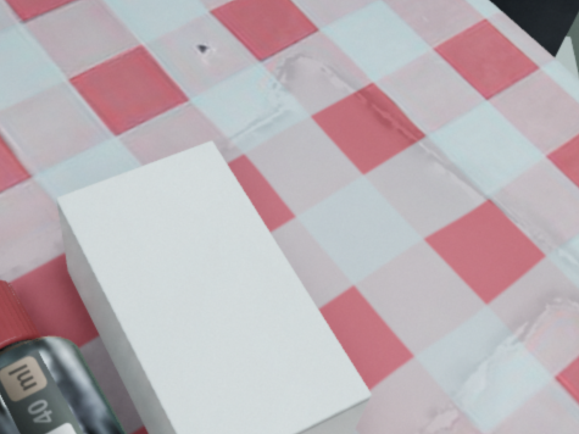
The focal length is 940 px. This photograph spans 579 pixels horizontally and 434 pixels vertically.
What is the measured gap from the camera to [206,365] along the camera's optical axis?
1.031ft

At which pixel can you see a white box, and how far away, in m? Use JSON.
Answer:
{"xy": [237, 394], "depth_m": 0.310}

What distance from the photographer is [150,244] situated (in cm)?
33.6

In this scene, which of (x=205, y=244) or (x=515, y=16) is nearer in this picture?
(x=205, y=244)

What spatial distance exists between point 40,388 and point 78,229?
2.24 inches

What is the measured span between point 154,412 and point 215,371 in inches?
1.14

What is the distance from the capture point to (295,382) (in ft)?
1.03

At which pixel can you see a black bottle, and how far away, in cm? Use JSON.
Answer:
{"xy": [10, 400], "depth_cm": 33.1}

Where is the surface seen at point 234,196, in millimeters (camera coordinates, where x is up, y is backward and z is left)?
(7, -351, 20)

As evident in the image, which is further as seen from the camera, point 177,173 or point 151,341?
point 177,173

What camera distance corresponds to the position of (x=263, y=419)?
0.31 meters

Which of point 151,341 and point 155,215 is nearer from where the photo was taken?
point 151,341

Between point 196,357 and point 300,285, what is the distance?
0.04 m

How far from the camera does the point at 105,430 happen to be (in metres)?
0.33

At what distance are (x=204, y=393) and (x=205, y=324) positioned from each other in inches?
0.97

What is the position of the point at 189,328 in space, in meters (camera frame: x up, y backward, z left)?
(-0.038, -0.321, 0.034)

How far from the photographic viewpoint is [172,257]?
33.5 centimetres

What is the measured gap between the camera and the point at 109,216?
0.34 meters

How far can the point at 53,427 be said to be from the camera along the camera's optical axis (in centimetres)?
32.7
